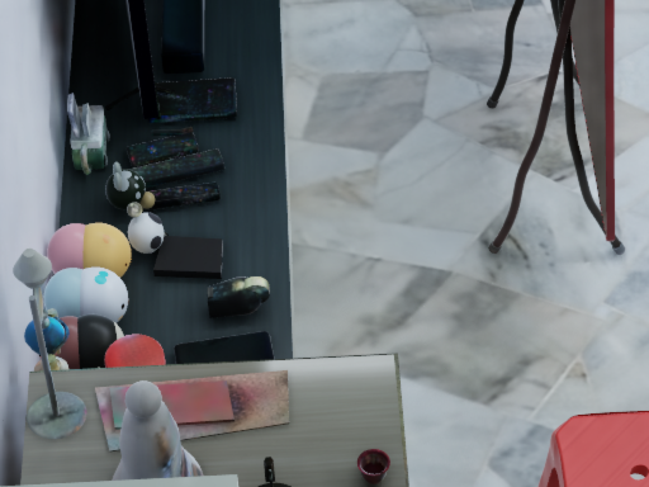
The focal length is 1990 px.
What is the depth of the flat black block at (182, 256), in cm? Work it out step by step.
Actual size: about 12.2 cm
Edge pixels: (157, 255), (221, 259)
Size in the image = sqrt((221 - 157)^2 + (259 - 255)^2) = 64 px
Depth = focal length * actual size / size in the image = 1990 * 12.2 / 64 = 379.3 cm
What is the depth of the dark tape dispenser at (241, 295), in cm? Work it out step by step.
Actual size: about 11.2 cm
Edge pixels: (208, 299), (269, 293)
Size in the image = sqrt((269 - 208)^2 + (299 - 293)^2) = 61 px
Depth = focal length * actual size / size in the image = 1990 * 11.2 / 61 = 365.4 cm
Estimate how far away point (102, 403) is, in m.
3.059
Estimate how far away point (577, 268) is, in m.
4.453
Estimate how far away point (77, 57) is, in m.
4.120
